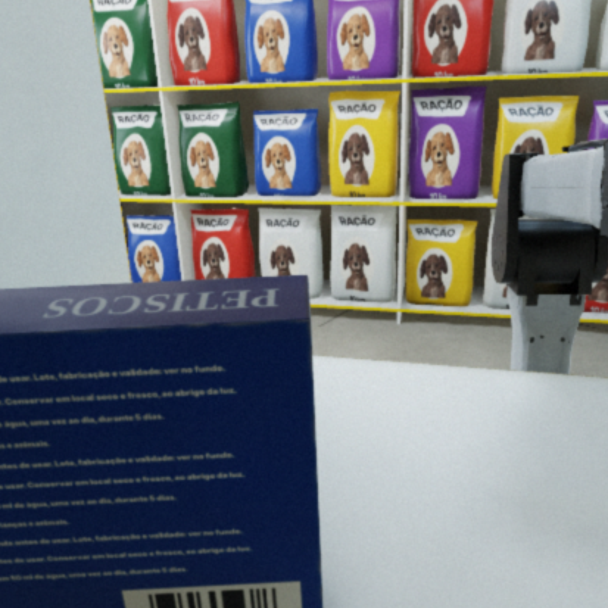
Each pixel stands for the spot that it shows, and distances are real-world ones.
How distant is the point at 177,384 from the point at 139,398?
0.4 inches.
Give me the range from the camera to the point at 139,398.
5.4 inches.
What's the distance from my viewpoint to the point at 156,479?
5.8 inches.
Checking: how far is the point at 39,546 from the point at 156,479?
1.5 inches.
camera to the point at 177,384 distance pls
5.4 inches.
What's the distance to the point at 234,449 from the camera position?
5.7 inches.
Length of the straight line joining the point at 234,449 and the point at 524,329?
19.4 inches.
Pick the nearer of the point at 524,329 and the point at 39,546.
The point at 39,546.
